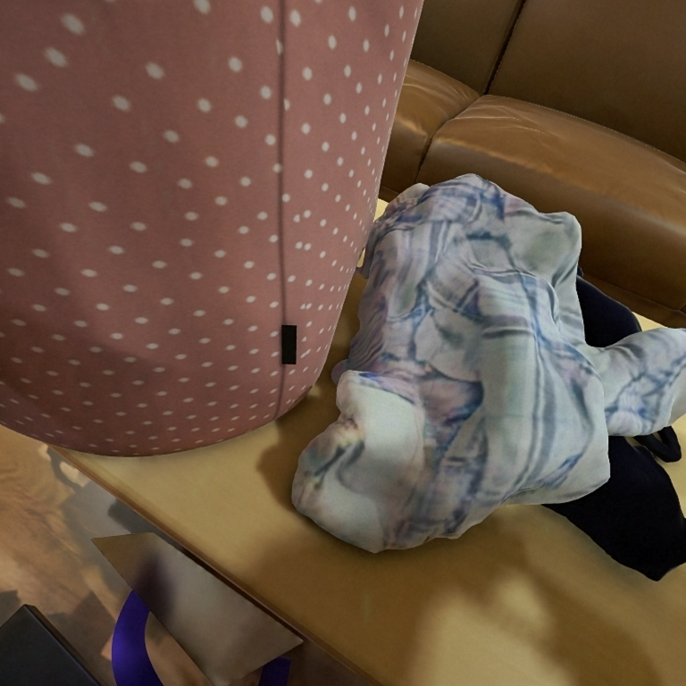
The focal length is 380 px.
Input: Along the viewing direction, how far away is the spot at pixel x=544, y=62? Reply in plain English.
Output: Depth: 102.4 cm.
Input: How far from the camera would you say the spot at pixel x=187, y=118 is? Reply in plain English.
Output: Close to 13.5 cm.
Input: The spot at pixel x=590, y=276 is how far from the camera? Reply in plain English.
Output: 79.5 cm or so.
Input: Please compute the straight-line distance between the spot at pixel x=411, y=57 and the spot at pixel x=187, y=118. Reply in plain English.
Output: Around 128.0 cm.
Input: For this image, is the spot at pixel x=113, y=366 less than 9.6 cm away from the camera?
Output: no
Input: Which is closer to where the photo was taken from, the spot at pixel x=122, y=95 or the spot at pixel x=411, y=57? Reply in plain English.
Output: The spot at pixel x=122, y=95, it seems.
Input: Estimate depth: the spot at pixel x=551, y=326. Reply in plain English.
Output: Maybe 26.0 cm.
